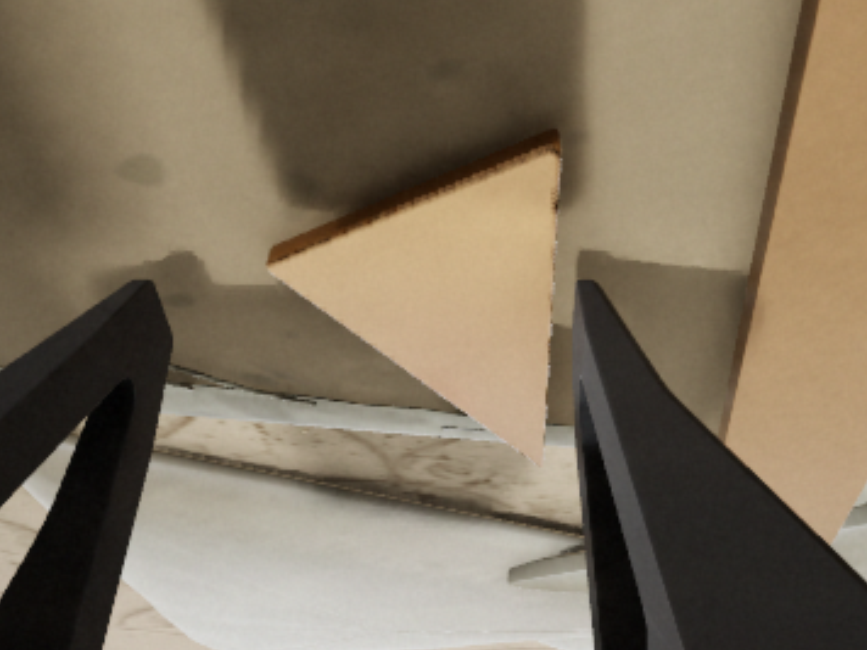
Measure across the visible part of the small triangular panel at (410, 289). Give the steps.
Real size ≈ 4.4 cm
Endpoints: (284, 282), (552, 298)
Size in the image = √((552 - 284)² + (298 - 282)²) = 268 px
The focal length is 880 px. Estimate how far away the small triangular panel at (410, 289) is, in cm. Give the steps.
Distance = focal length × real size / size in the image = 880 × 4.4 / 268 = 14.4 cm
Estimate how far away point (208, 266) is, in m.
0.149
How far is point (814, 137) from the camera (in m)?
0.115
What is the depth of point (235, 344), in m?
0.170
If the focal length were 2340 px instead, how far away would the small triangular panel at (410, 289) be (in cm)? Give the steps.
Distance = focal length × real size / size in the image = 2340 × 4.4 / 268 = 38.4 cm
